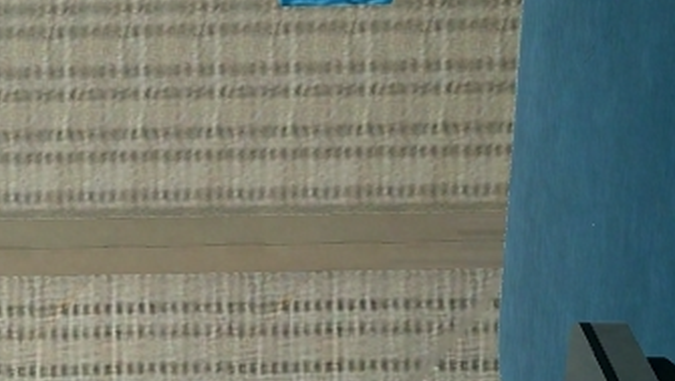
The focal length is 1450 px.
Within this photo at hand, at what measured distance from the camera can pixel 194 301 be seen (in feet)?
4.883

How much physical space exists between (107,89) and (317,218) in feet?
0.829

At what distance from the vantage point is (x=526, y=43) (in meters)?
1.134

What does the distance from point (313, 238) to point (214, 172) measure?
123 mm

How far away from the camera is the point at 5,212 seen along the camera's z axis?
147.7cm

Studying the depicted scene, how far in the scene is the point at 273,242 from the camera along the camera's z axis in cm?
149.3

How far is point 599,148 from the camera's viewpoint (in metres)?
0.893

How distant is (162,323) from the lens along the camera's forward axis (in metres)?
1.485

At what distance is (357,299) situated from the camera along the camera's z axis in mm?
1499

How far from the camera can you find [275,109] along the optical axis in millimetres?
1489

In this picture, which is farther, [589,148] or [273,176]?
[273,176]

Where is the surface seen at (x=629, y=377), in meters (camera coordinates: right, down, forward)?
(0.037, 0.024, 0.188)

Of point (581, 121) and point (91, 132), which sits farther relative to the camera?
point (91, 132)

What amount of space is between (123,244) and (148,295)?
0.190 feet

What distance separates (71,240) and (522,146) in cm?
54.2

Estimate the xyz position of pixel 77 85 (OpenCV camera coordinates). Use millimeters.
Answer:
(-266, -108, 1475)

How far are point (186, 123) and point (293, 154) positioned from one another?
114 mm

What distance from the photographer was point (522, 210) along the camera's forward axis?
1143 millimetres

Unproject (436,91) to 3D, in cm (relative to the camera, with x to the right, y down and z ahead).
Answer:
(10.0, -10.1, 149.9)

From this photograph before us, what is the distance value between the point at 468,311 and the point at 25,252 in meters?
0.462

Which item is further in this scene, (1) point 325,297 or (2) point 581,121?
(1) point 325,297
